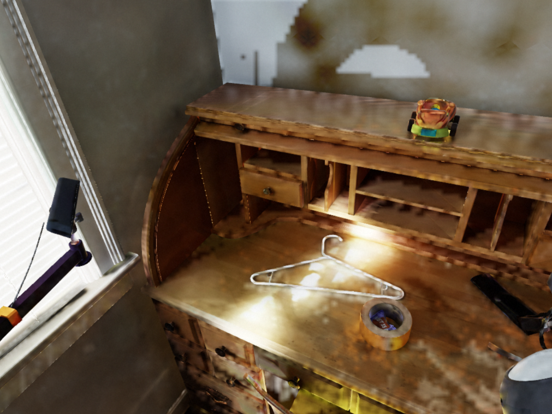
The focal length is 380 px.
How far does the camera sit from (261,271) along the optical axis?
109.8 centimetres

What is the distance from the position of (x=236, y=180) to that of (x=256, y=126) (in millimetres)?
360

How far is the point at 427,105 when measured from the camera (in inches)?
32.29

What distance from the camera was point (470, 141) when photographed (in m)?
0.785

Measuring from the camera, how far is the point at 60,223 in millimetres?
583

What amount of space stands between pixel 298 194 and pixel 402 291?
38.0 centimetres

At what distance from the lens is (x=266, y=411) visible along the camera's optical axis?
1186mm

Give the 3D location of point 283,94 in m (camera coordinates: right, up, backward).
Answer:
(0.021, 0.325, -1.098)

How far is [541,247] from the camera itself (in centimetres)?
81.3

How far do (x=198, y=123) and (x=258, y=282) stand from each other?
477mm

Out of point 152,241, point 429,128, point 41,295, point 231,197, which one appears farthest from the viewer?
point 231,197

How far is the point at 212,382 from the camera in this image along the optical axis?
1.227 metres

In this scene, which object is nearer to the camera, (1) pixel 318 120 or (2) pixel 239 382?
(1) pixel 318 120

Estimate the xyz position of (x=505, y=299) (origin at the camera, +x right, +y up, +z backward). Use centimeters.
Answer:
(57.4, -22.9, -94.8)

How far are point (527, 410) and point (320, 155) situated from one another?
0.679 m

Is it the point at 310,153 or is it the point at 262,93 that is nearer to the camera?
the point at 310,153

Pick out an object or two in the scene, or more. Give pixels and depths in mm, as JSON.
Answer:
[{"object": "white clothes hanger", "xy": [372, 276], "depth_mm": 1055}, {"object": "brown wooden furniture", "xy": [503, 181], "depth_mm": 747}, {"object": "small drawer", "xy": [276, 182], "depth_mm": 1084}, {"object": "orange toy car", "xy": [435, 116], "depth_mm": 769}, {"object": "black elongated block", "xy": [511, 301], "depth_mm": 938}]

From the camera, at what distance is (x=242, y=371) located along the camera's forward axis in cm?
108.4
